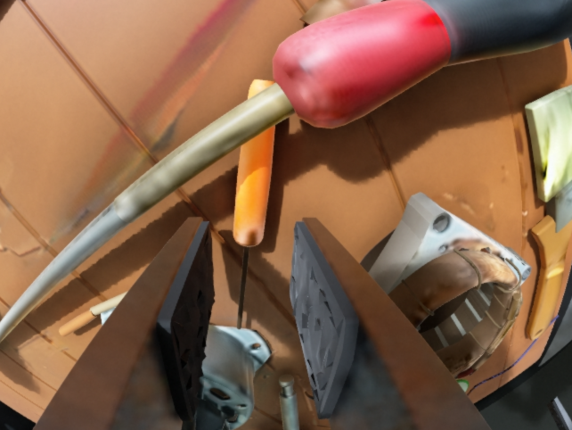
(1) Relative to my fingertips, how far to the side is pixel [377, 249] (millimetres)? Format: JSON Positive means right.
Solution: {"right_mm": 42}
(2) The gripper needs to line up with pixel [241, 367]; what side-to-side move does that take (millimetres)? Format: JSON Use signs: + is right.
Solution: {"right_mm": -4}
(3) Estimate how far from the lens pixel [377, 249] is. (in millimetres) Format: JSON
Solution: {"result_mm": 88}
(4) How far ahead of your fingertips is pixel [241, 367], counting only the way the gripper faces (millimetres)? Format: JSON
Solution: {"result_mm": 9}
